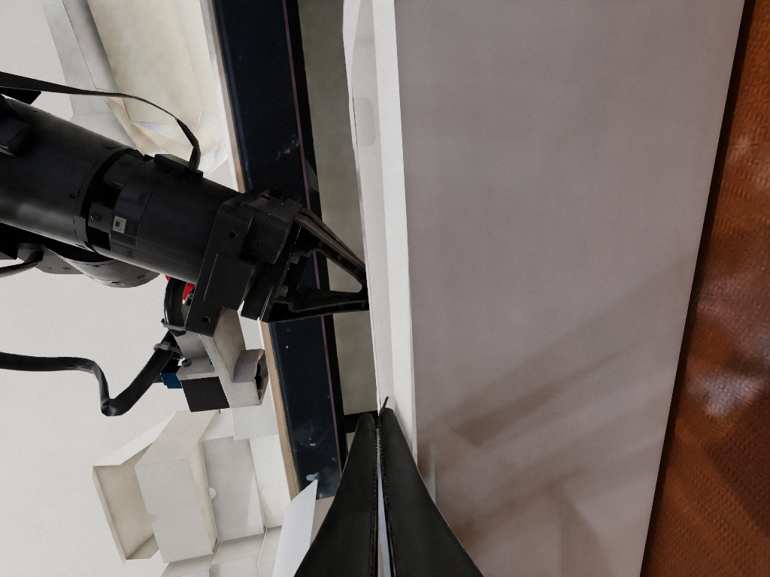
Operator: In the tool frame, what's the up-or-down component of the offset to point (490, 43) from the tool axis? Report lengths in centimetres. Roughly is fine. Number only. Use signs: + is down.
Robot: -9
Operator: In the tool frame, what's the up-or-down component of the offset to point (162, 199) from the tool axis? Report lengths in centimetres. Roughly is fine. Number only. Use signs: + is down.
Robot: -5
Operator: In the tool frame, what's the up-or-down component of the offset to point (636, 158) from the tool axis? Report lengths in centimetres. Roughly is fine. Number only. Positive means down.
Robot: -7
Operator: Is point (490, 43) on the left or right of the gripper as seen in the photo?
Robot: right
Operator: In the direction the fingers point, how far is point (162, 199) ahead of the jaws? Report lengths in centimetres. Roughly is fine. Number only.
Robot: 9
Operator: So is point (636, 158) left of the fingers, or right of them?
Robot: right
